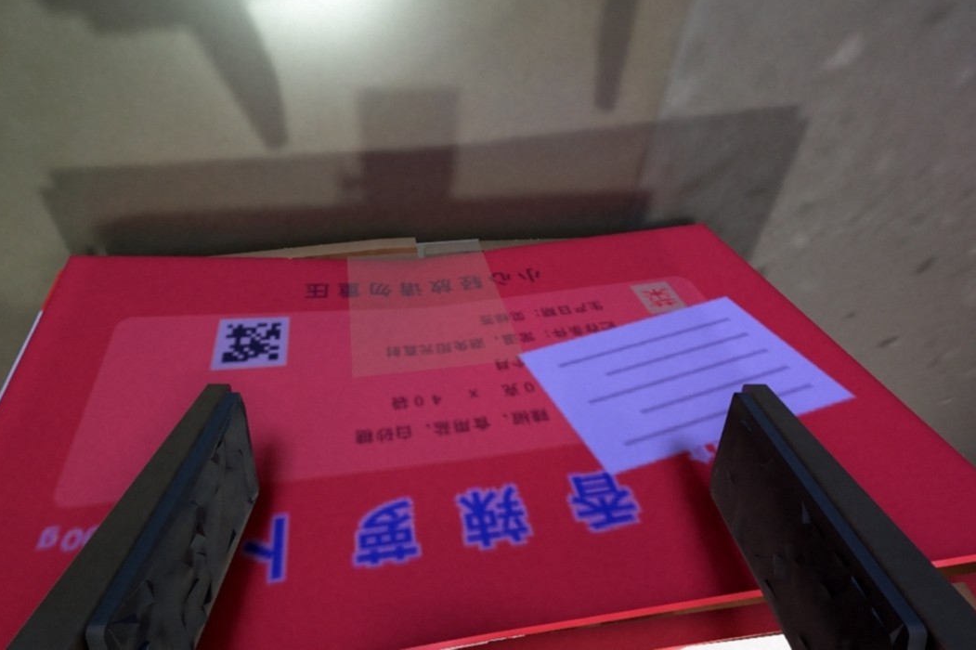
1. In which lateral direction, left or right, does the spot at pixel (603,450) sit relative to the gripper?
right
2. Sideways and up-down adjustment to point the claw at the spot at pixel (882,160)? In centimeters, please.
14.9 right and 2.3 up
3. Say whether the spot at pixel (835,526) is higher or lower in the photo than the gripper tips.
lower
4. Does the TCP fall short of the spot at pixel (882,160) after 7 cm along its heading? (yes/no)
yes
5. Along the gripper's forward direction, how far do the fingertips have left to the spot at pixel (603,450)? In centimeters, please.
1.9
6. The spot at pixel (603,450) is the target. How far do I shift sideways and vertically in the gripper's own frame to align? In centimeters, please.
2.8 right and 1.9 down
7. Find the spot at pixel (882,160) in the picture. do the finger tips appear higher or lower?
lower
